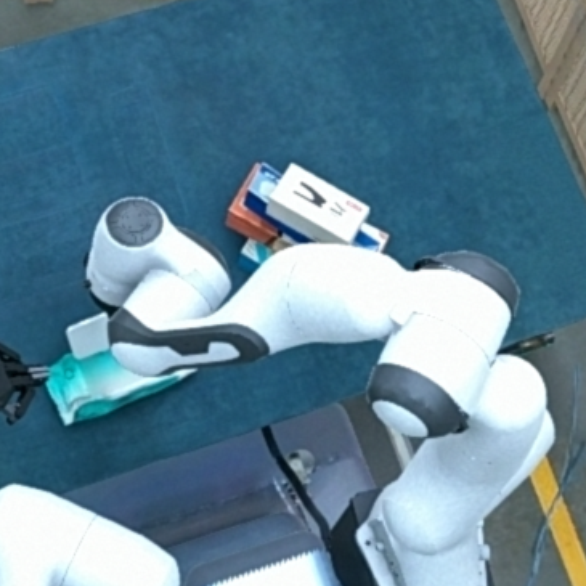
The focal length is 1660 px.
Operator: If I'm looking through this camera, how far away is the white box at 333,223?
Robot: It's 2.34 metres away.
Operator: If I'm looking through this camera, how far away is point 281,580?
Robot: It's 2.34 metres away.
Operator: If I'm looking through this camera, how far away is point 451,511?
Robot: It's 2.00 metres away.
